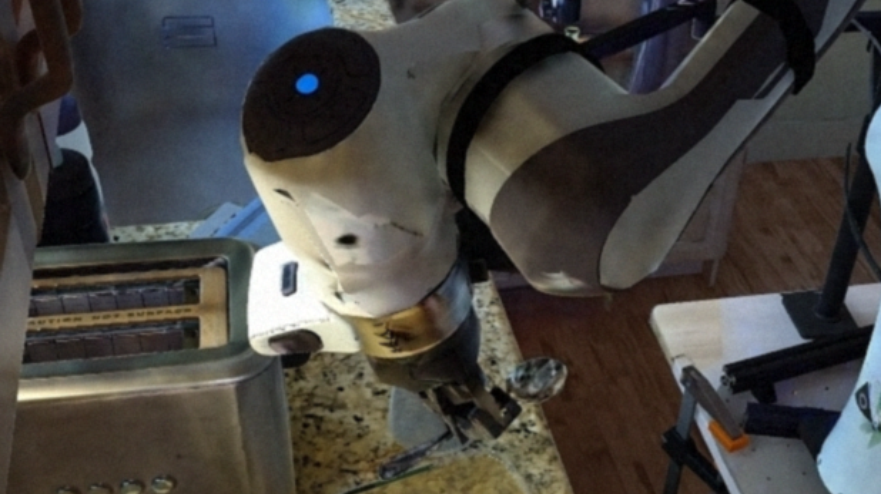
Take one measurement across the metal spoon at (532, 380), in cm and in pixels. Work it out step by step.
Physical span ≈ 4.9 cm
Endpoints: (504, 380), (565, 380)
Span in pixels = 565 - 504 = 61 px
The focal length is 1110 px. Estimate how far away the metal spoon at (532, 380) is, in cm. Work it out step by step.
Depth = focal length * physical span / span in pixels = 1110 * 4.9 / 61 = 89.2 cm
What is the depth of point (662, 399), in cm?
247.0
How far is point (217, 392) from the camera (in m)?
0.81
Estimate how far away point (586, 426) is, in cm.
238.6
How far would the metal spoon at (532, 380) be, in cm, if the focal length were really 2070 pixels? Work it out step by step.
Depth = focal length * physical span / span in pixels = 2070 * 4.9 / 61 = 166.3 cm
